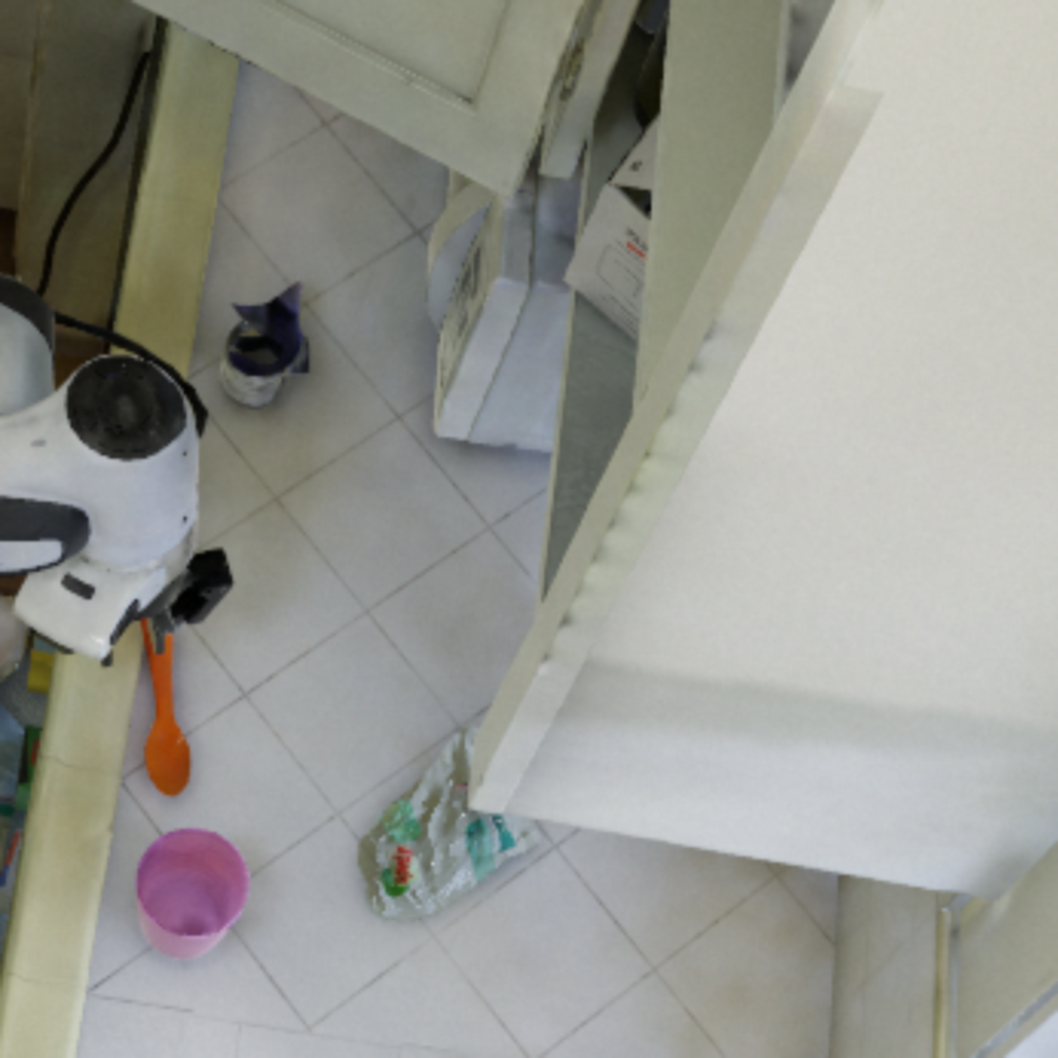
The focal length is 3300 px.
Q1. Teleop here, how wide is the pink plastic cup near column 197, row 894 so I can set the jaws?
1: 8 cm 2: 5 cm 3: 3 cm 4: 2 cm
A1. 1

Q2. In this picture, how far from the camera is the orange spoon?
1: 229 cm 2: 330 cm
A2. 1

